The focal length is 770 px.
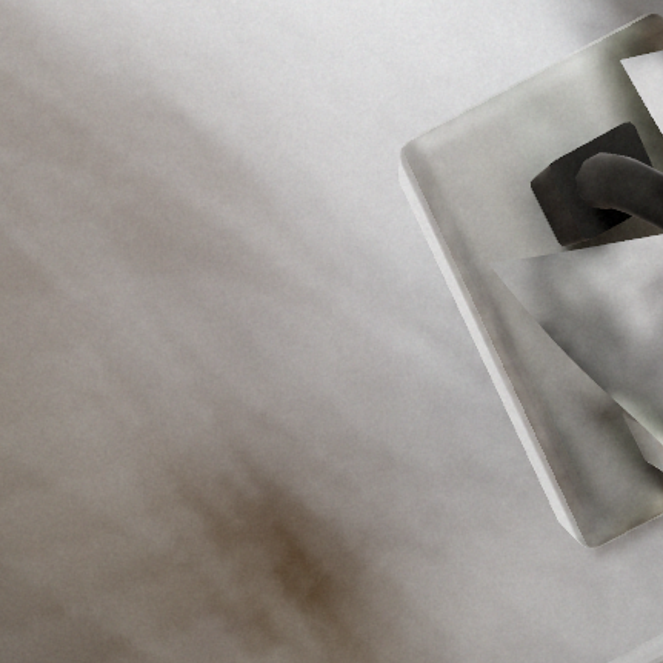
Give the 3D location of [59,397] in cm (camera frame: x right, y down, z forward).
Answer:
(-8.3, 2.1, 24.9)

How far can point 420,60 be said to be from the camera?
24.2cm

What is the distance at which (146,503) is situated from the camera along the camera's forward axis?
24.6 centimetres

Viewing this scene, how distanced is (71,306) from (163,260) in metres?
0.032

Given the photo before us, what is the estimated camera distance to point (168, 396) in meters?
0.246

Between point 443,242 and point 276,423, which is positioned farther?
point 276,423

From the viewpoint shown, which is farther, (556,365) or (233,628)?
(233,628)

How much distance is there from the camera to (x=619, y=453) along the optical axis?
20.1 cm

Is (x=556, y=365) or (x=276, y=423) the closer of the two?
(x=556, y=365)

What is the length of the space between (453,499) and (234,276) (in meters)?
0.098

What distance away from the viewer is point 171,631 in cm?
24.5

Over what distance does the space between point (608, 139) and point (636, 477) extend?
90mm

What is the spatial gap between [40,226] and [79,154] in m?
0.025

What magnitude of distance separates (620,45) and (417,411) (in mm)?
117

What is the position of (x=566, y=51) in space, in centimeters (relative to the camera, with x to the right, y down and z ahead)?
(7.3, -8.5, 23.9)

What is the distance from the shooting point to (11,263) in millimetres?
251

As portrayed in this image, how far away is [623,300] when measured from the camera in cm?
12.3

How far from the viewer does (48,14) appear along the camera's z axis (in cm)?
25.1

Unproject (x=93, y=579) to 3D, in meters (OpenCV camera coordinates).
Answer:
(-0.075, 0.079, 0.247)

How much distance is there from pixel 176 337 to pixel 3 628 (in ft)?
0.353

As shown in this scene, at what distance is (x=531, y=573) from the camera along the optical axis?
0.236m
